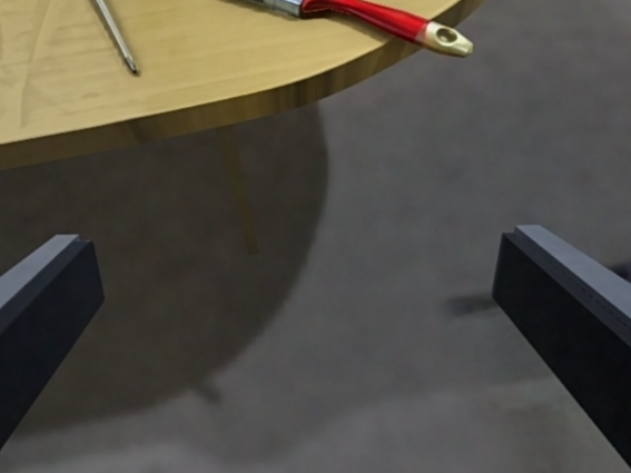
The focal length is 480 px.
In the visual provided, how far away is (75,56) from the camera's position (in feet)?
1.078

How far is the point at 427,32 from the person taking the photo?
0.326m

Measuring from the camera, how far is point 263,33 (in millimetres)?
340

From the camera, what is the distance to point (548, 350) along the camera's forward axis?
70 mm

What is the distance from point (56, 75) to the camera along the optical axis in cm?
32.0

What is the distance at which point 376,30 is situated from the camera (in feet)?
1.124

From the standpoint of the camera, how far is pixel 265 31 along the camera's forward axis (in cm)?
34.1

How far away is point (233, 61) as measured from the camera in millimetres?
328
